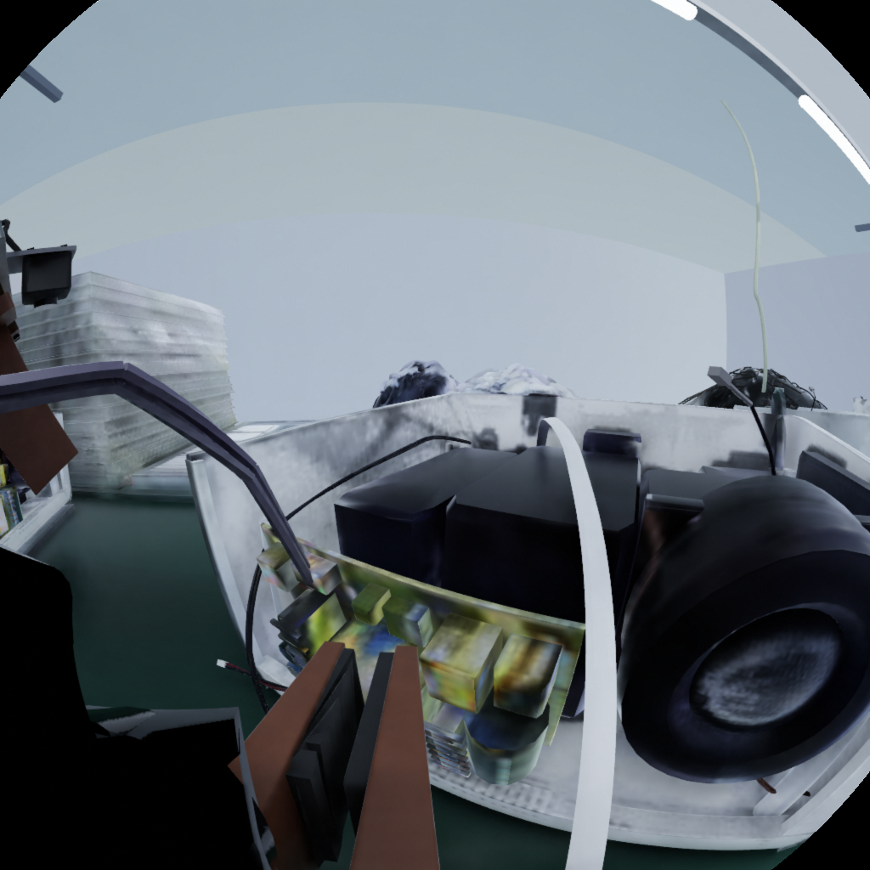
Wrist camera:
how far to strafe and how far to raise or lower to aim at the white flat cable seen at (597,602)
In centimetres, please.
Right: 4.8cm, up: 1.8cm.
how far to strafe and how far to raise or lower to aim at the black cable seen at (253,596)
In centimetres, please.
Left: 5.1cm, up: 0.0cm.
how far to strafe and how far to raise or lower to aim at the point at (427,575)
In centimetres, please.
Right: 1.0cm, up: 0.5cm.
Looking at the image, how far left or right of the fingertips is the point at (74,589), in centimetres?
Left: 24.9cm.
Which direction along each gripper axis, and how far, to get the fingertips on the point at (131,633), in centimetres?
Left: 16.4cm, down: 5.7cm, forward: 8.7cm.
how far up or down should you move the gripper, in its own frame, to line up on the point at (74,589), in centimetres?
Down: 5.2cm.
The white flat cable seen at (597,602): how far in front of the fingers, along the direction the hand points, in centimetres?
0.6cm.
